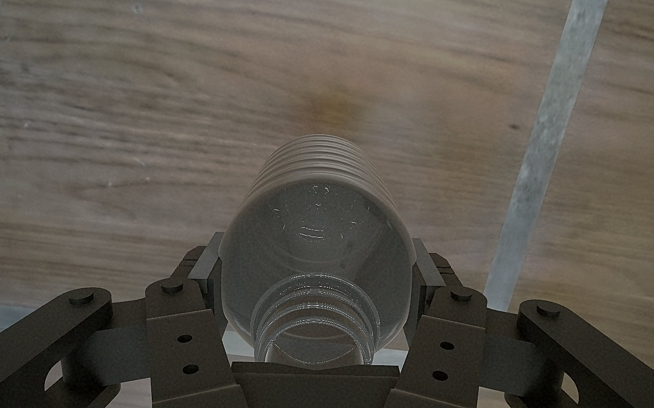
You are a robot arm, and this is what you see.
What distance is the plastic bottle at pixel (284, 296) from the camera at?
A. 20 centimeters
B. 10 centimeters
Answer:
B
From this vantage point, how far off is the surface at (407, 335)?
A. 26 centimeters
B. 98 centimeters
C. 50 centimeters
D. 13 centimeters
Answer:
D
Let me know the depth of the surface at (82, 259).
A. 9 centimeters
B. 29 centimeters
C. 50 centimeters
D. 16 centimeters
Answer:
B
Could you check which is nearer to the camera, the surface at (323, 5) or the surface at (575, 389)?
A. the surface at (323, 5)
B. the surface at (575, 389)
Answer:
A
Tell me how far into the scene the surface at (91, 187) sits, measured from the camera.
A. 27 centimeters
B. 43 centimeters
Answer:
A
Tell me how far into the scene the surface at (644, 214) sits, measured from the camera.
A. 53 centimeters
B. 28 centimeters
Answer:
B
